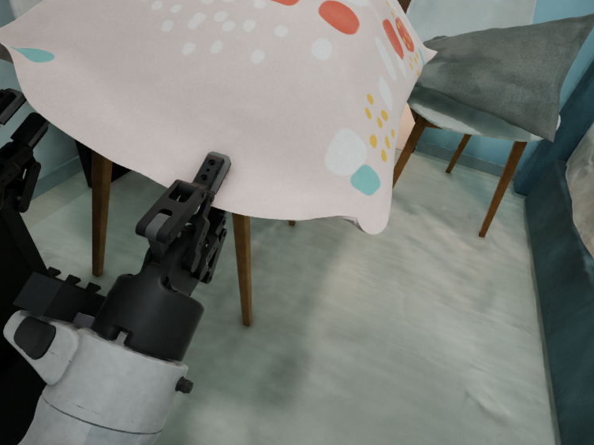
The segment joining the white chair at (99, 216) and pixel (421, 131) has a length of 32 inches.
The grey cushion at (516, 72) and pixel (515, 209) sit about 28 inches from each other.
The grey cushion at (516, 72) is at a depth of 33 inches.
The distance between the lens and the white chair at (99, 216) is 30 inches.
Along the camera's viewing axis, pixel (515, 209) is 54 inches out.
From the viewpoint of this photo, pixel (325, 171) is 13 inches away.
Pixel (293, 42) sits 14 inches from the camera.
